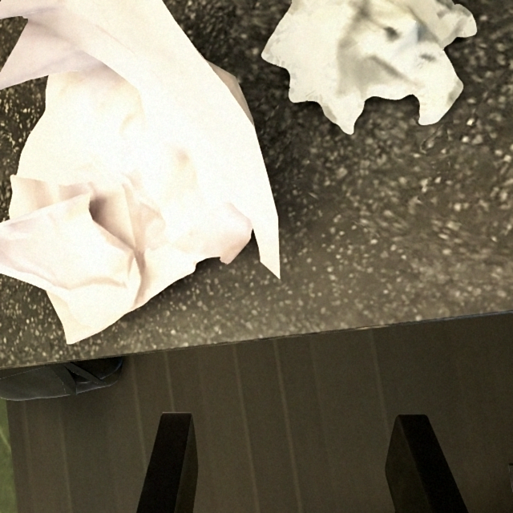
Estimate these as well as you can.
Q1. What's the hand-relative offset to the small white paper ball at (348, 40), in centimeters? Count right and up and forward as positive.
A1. +2.5, +7.8, +11.0

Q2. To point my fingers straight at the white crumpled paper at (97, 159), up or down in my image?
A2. up

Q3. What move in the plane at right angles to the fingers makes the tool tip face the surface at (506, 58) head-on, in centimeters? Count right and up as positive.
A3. +8.6, +7.2

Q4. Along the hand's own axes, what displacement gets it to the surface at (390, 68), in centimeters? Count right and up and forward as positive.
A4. +4.1, +6.9, +10.6

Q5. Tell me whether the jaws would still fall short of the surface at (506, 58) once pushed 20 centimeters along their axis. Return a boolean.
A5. False

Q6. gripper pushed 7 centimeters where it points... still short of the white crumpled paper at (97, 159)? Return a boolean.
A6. True

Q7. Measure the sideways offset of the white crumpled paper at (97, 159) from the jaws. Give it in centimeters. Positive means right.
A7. -8.4

